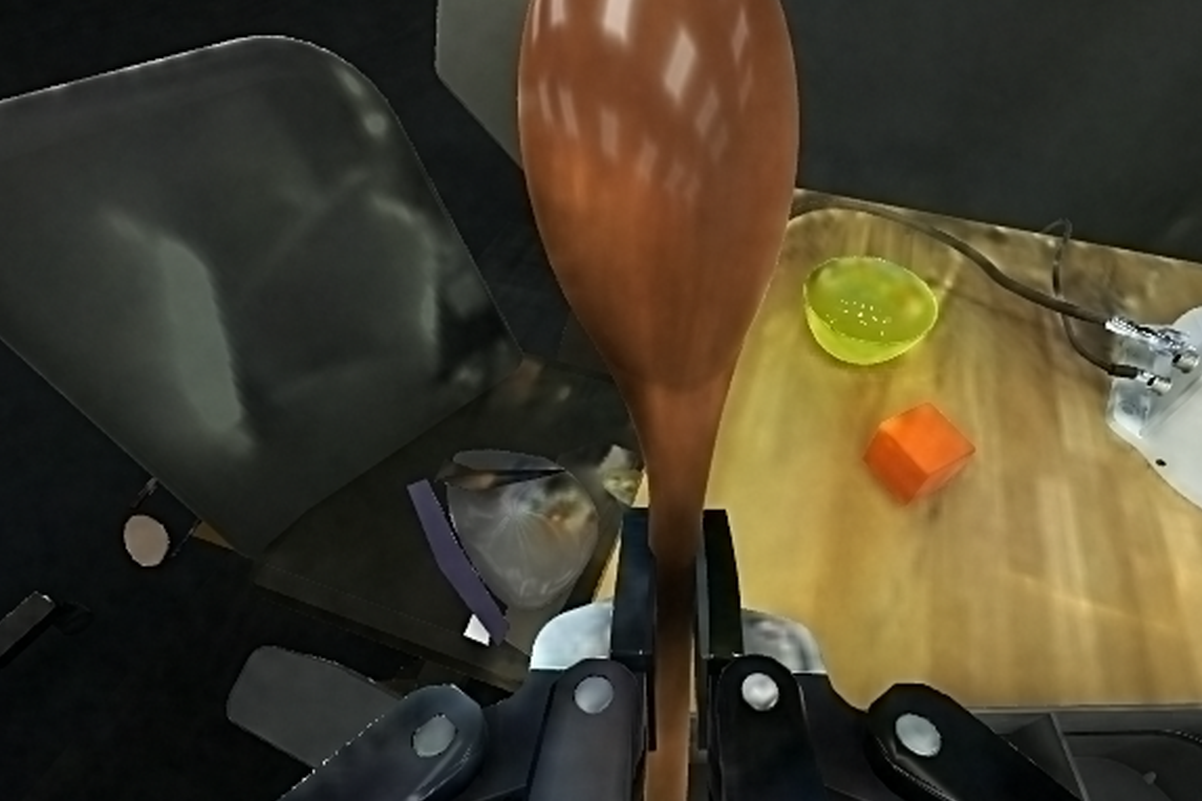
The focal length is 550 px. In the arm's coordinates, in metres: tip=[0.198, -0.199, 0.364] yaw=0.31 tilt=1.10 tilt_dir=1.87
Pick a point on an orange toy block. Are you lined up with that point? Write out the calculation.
Orange toy block: pixel (909, 441)
Going straight down, the gripper lands at: (663, 729)
Error right in the image ≈ 0.184 m
Error up in the image ≈ 0.180 m
Image right, in the arm's axes = (cos(yaw), sin(yaw)) = (cos(0.31), sin(0.31)) = (0.952, 0.305)
Image up, in the arm's axes = (-sin(yaw), cos(yaw)) = (-0.305, 0.952)
Move = error right * image right + error up * image up = 0.184 * (0.952, 0.305) + 0.180 * (-0.305, 0.952) = (0.120, 0.227) m
New position = tip + move = (0.198, -0.199) + (0.120, 0.227) = (0.318, 0.028) m
Length of the move = sqrt(0.120^2 + 0.227^2) = 0.257 m
Lined up (within 0.02 m)? 0.257 >= 0.02, so no
